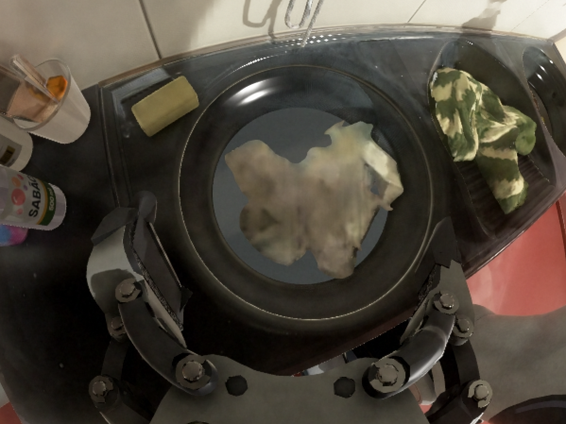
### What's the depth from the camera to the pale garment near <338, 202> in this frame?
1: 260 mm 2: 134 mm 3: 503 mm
3

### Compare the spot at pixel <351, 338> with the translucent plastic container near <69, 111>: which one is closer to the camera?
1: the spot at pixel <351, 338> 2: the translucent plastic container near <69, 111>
2

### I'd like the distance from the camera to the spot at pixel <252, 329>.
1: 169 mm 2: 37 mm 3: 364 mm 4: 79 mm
3

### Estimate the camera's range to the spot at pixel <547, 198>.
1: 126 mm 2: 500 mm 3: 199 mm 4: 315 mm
2

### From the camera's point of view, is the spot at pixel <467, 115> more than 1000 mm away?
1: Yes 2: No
2

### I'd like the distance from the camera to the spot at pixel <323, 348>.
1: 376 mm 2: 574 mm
1

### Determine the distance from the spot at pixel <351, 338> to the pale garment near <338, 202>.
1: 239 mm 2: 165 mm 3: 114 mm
1

